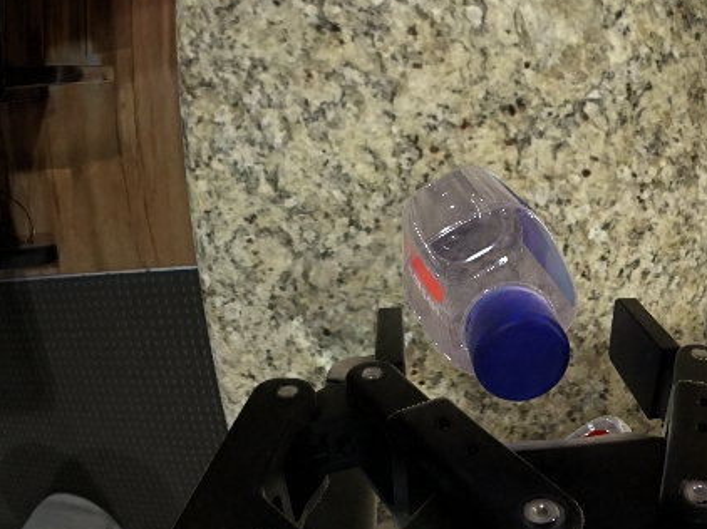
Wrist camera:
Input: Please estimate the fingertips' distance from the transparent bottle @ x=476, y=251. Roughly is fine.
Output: I estimate 3 cm.
